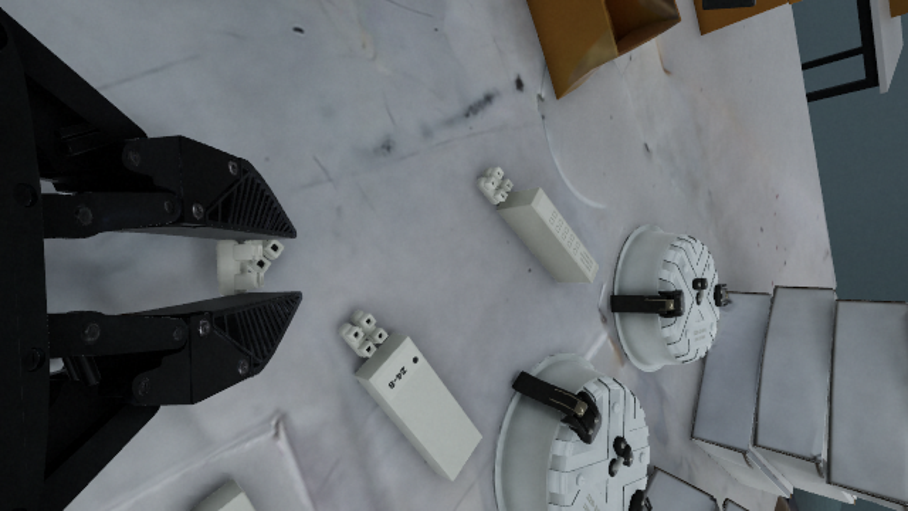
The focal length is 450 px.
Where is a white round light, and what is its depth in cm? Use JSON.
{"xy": [681, 290], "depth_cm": 43.0}
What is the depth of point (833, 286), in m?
1.141
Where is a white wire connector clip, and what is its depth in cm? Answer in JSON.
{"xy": [230, 261], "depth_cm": 18.1}
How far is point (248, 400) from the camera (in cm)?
22.5
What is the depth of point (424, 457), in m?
0.289
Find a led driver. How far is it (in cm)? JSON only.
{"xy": [386, 375], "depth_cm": 25.6}
